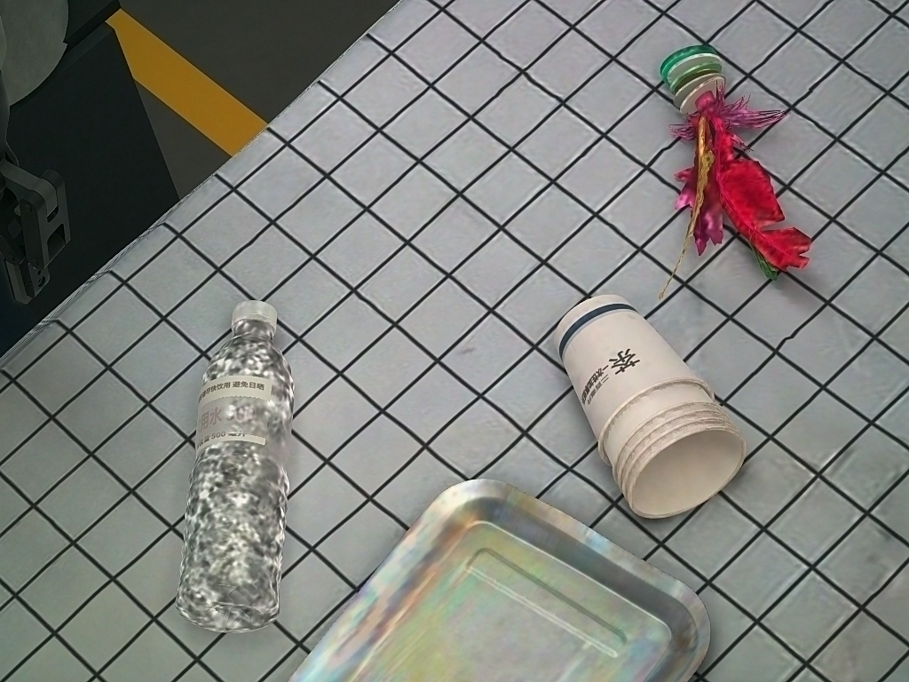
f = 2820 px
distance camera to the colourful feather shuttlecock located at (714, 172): 1.8 meters
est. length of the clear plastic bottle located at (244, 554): 0.2 meters
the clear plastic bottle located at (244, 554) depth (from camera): 1.6 meters
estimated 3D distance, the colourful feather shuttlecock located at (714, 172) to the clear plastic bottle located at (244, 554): 0.4 meters
